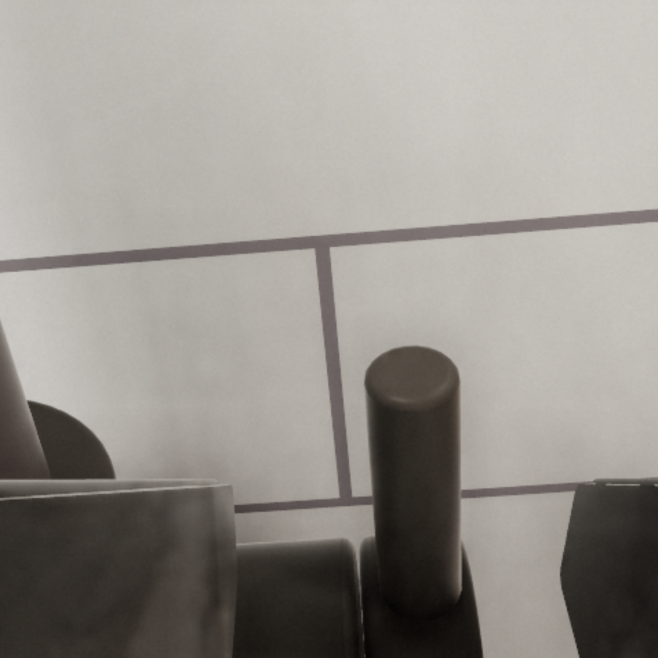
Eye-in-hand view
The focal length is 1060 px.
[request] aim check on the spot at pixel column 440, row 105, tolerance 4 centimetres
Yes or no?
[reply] yes
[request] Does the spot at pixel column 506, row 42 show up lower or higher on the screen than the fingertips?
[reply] higher
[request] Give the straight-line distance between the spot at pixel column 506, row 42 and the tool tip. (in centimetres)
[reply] roughly 4.4 centimetres
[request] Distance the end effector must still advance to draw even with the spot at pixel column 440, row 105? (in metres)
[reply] roughly 0.026 metres
